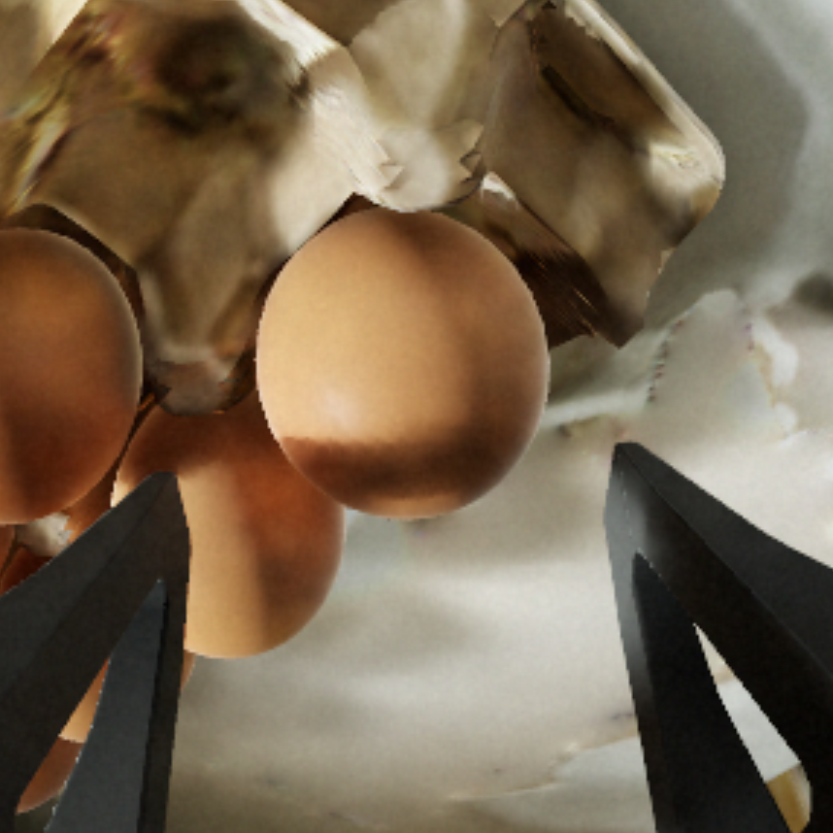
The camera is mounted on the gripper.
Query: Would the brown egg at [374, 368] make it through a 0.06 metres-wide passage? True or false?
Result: true
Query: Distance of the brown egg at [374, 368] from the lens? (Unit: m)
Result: The brown egg at [374, 368] is at a depth of 0.111 metres.
